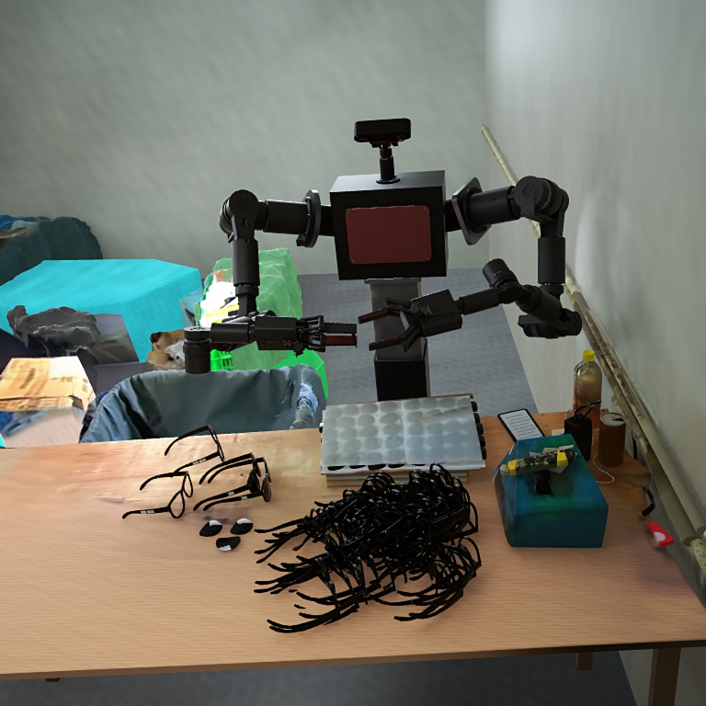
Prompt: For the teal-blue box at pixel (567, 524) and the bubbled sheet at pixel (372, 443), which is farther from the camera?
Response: bubbled sheet

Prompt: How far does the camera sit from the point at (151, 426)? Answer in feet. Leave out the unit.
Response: 8.7

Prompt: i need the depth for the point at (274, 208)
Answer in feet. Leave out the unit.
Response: 7.4

